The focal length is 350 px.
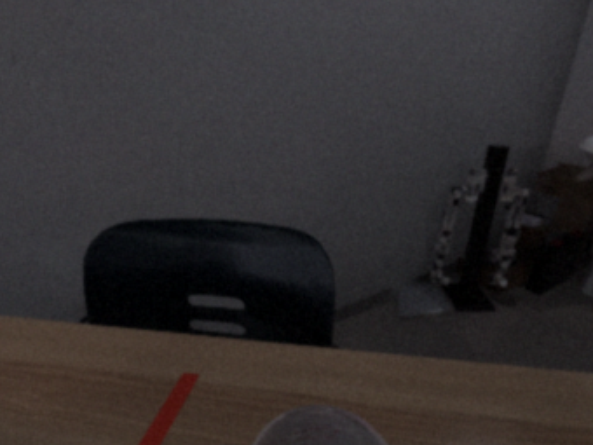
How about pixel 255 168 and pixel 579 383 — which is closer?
pixel 579 383

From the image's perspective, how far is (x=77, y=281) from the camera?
98.3 cm

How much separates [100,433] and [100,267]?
1.152 ft

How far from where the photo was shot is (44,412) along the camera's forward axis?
349 millimetres

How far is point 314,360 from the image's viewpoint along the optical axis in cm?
40.1

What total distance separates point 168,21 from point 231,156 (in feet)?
1.200

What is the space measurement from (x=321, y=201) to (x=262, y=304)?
0.765 m

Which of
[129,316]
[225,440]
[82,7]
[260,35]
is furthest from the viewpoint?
[260,35]

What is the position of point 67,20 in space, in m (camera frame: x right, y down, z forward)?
(-0.503, -0.440, 0.811)

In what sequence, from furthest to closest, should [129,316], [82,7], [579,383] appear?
[82,7] > [129,316] > [579,383]

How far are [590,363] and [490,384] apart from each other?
138.6cm

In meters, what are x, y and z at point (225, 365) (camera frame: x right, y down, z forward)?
(-0.082, 0.171, 0.399)

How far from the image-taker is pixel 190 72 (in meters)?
0.963

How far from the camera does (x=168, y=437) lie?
12.51 inches

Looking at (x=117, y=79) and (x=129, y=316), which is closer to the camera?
(x=129, y=316)

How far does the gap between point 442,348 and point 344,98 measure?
42.08 inches

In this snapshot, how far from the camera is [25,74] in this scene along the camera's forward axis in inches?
31.61

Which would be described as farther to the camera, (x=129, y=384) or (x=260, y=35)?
(x=260, y=35)

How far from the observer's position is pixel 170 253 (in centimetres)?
62.4

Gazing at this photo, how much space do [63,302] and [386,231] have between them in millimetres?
1223

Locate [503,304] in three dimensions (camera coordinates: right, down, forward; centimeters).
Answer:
(103.2, 41.6, 166.2)

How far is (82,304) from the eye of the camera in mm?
1009

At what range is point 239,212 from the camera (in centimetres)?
116.3
